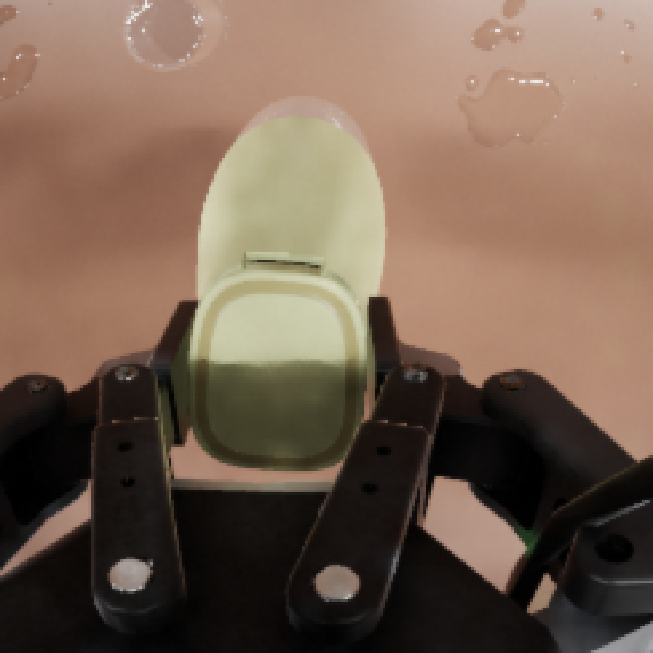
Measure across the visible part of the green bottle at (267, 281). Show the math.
Physical size ≈ 4.6 cm
Opposite edges: (198, 276), (376, 290)
Apparent size = √((376 − 198)² + (290 − 276)²) = 179 px
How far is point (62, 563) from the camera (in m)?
0.08
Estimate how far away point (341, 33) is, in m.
0.34
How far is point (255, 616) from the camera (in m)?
0.07
